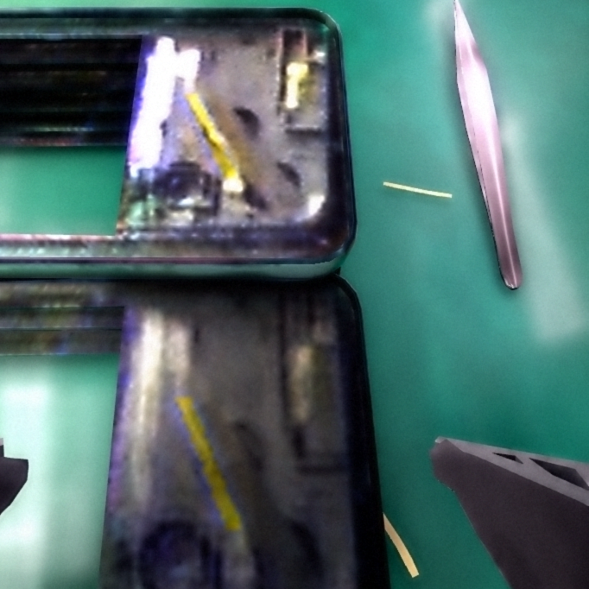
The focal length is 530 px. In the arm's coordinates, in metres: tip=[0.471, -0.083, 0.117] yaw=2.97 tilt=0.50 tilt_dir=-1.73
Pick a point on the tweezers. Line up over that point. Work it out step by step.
Tweezers: pixel (505, 248)
Spot straight below the gripper: (231, 472)
Offset right in the picture ≈ 0.088 m
Offset up in the picture ≈ 0.071 m
Picture right, in the arm's axes = (cos(yaw), sin(yaw)) = (cos(2.97), sin(2.97)) = (-0.985, 0.171)
Picture up, in the arm's axes = (-sin(yaw), cos(yaw)) = (-0.171, -0.985)
Move = offset right × picture right + offset up × picture up = 0.088 × (-0.985, 0.171) + 0.071 × (-0.171, -0.985) = (-0.099, -0.055) m
New position = tip + move = (0.471, -0.083) + (-0.099, -0.055) = (0.372, -0.138) m
Distance to move = √((-0.099)² + (-0.055)²) = 0.113 m
Lined up before moving (within 0.02 m)? 0.113 ≥ 0.02, so no
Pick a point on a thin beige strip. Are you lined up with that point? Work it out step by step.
Thin beige strip: pixel (394, 536)
Spot straight below the gripper: (231, 472)
Offset right in the picture ≈ 0.042 m
Offset up in the picture ≈ -0.014 m
Picture right, in the arm's axes = (cos(yaw), sin(yaw)) = (cos(2.97), sin(2.97)) = (-0.985, 0.171)
Picture up, in the arm's axes = (-sin(yaw), cos(yaw)) = (-0.171, -0.985)
Move = offset right × picture right + offset up × picture up = 0.042 × (-0.985, 0.171) + (-0.014) × (-0.171, -0.985) = (-0.039, 0.021) m
New position = tip + move = (0.471, -0.083) + (-0.039, 0.021) = (0.432, -0.062) m
Distance to move = √((-0.039)² + 0.021²) = 0.044 m
Lined up (within 0.02 m)? 0.044 ≥ 0.02, so no
